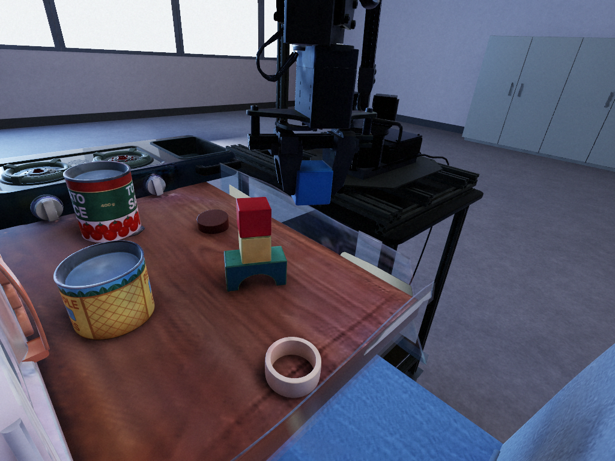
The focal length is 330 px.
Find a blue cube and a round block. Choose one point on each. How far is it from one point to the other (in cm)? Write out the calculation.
Blue cube: pixel (313, 174), depth: about 26.1 cm
Round block: pixel (220, 217), depth: about 44.1 cm
Difference across the image: about 12.3 cm
Depth difference = 44.1 - 26.1 = 18.0 cm
Straight-line distance = sqrt(difference across the image^2 + depth difference^2) = sqrt(12.3^2 + 18.0^2) = 21.8 cm
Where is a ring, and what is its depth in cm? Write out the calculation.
Location: (285, 347)
Opposite edges: (293, 336), (293, 397)
Apparent span = 397 - 336 = 61 px
Actual span: about 4.4 cm
Distance from the camera = focal length * actual span / apparent span = 330 * 4.4 / 61 = 23.8 cm
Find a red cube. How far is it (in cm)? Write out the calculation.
Location: (253, 221)
Opposite edges: (253, 197), (255, 237)
Apparent span = sqrt((255 - 253)^2 + (237 - 197)^2) = 40 px
Actual span: about 3.9 cm
Distance from the camera = focal length * actual span / apparent span = 330 * 3.9 / 40 = 32.2 cm
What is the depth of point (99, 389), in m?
0.233
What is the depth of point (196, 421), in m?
0.218
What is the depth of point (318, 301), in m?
0.329
